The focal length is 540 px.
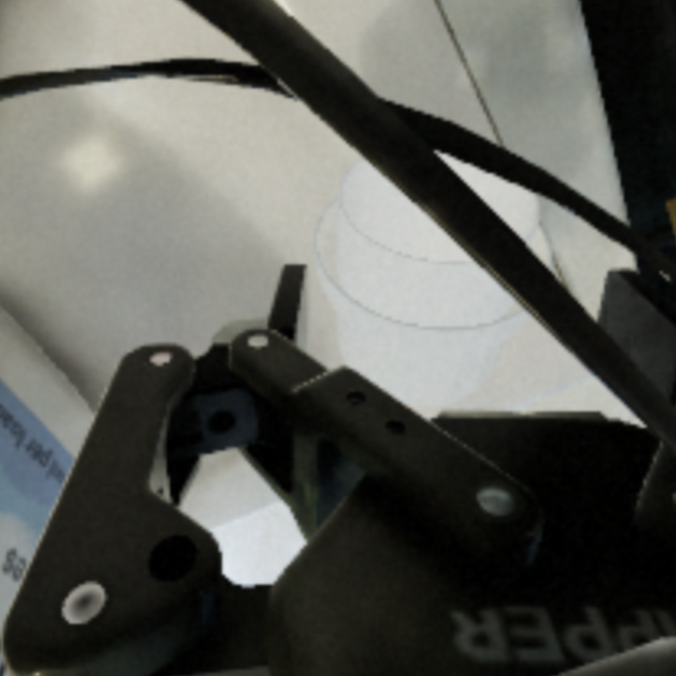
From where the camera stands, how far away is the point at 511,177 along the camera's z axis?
0.055m

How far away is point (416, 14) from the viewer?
148 millimetres

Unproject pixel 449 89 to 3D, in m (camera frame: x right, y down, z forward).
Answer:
(0.038, -0.088, 0.165)

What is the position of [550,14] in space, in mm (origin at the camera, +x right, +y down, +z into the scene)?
(68, -106, 149)

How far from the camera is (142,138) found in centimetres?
17.7

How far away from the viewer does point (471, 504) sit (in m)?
0.076

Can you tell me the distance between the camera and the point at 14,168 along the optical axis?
0.184 meters

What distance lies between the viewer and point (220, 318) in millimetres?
233

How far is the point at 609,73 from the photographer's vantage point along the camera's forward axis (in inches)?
42.32

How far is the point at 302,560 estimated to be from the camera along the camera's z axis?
7.8 cm

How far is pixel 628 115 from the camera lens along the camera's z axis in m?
1.145
